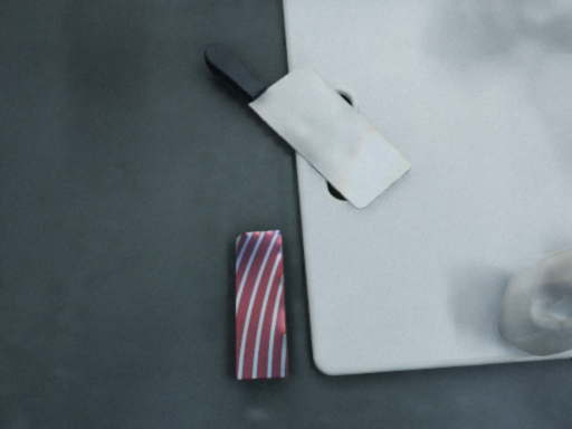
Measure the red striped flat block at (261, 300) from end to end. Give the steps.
Physical span ≈ 7.6 cm
Edges: (261, 231), (261, 379)
Span in pixels = 379 - 231 = 148 px
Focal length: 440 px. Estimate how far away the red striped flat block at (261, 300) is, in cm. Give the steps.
Distance = focal length × physical span / span in pixels = 440 × 7.6 / 148 = 22.6 cm
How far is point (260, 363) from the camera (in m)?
0.21
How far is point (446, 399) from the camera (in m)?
0.21
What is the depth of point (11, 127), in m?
0.29
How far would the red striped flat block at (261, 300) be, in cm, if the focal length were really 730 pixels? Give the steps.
Distance = focal length × physical span / span in pixels = 730 × 7.6 / 148 = 37.5 cm
